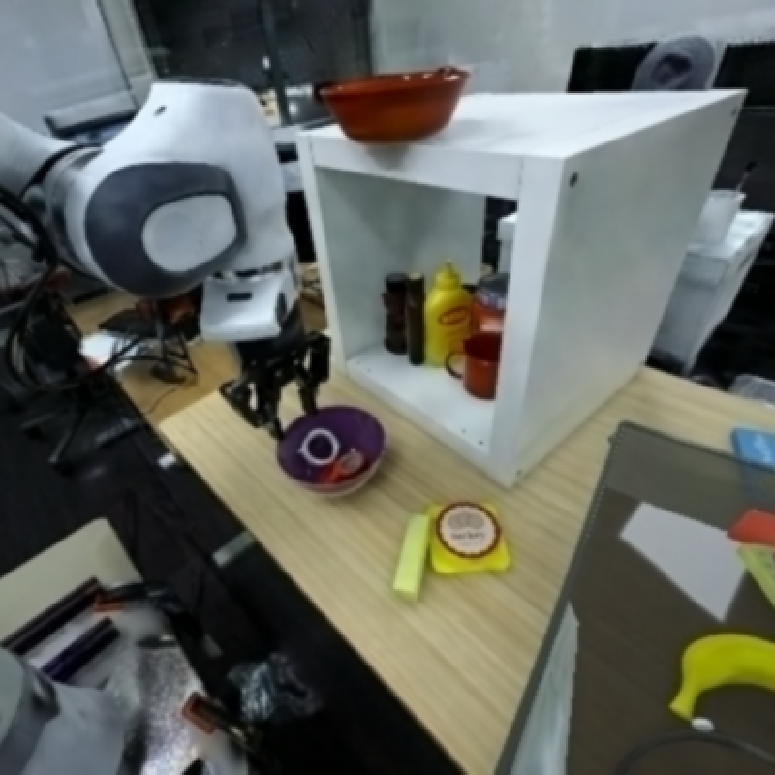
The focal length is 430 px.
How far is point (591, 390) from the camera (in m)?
0.63
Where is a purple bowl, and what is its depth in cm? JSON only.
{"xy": [363, 438], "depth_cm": 66.0}
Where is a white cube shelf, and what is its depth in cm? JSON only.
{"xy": [597, 301], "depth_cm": 49.8}
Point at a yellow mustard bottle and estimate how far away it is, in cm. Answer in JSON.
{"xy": [444, 334], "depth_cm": 71.6}
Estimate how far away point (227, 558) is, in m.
1.47
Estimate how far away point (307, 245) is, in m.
1.32
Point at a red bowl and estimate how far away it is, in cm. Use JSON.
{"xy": [421, 115], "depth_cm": 41.7}
